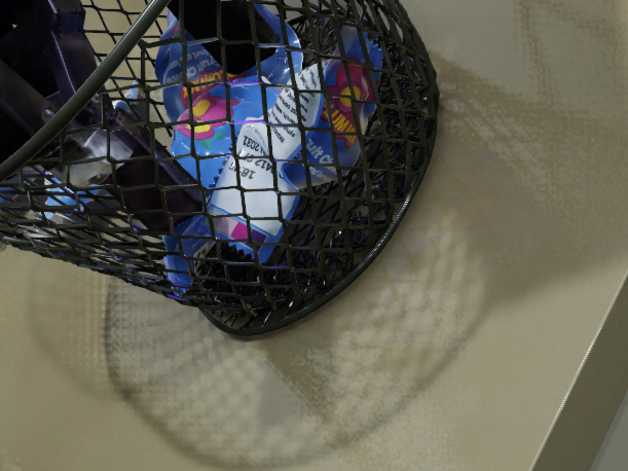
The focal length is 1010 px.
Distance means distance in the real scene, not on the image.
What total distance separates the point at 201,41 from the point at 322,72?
41mm

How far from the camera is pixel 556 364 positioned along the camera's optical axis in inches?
9.41

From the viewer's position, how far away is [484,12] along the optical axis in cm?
33.0

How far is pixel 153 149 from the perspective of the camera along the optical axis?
0.245m

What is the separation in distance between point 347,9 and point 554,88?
11.6 cm

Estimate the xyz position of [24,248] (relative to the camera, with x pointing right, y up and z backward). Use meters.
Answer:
(-0.082, -0.004, -0.292)

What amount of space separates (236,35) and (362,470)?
15.6 cm

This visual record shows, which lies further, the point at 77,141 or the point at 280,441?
the point at 280,441

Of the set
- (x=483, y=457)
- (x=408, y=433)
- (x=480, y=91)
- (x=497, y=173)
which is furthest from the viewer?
(x=480, y=91)

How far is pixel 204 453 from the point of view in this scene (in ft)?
1.036

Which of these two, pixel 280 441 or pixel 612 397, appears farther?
pixel 280 441

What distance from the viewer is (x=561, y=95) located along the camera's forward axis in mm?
284

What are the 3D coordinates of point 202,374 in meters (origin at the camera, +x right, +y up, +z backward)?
(-0.036, -0.046, -0.337)

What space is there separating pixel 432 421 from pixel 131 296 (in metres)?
0.173

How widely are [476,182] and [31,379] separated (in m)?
0.217

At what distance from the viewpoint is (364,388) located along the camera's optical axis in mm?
281

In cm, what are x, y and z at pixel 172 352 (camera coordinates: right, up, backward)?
(-4.9, -4.1, -35.6)

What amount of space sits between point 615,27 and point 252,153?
11.3 centimetres

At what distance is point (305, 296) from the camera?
32.0 centimetres

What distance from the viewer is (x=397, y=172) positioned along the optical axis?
0.295 m

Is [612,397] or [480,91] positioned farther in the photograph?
[480,91]

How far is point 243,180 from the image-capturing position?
305 mm

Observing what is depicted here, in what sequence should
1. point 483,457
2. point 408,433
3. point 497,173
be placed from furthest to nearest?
point 497,173, point 408,433, point 483,457
